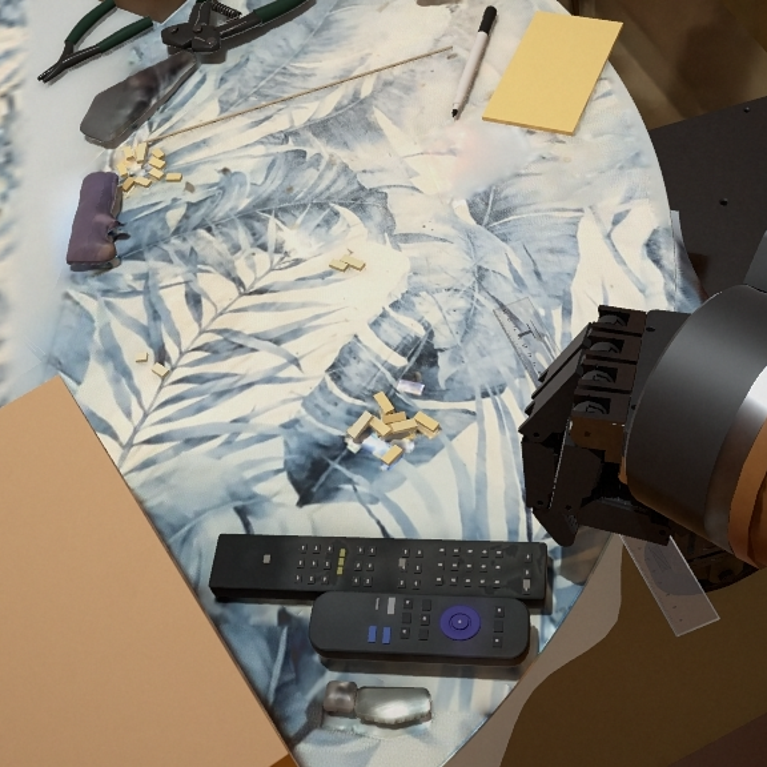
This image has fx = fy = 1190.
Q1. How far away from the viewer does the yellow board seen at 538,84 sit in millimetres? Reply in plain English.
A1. It's roughly 1043 mm from the lens.

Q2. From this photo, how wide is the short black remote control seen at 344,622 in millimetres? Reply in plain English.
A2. Around 43 mm, I'd say.

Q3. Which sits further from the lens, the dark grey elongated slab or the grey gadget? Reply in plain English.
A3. It would be the dark grey elongated slab.

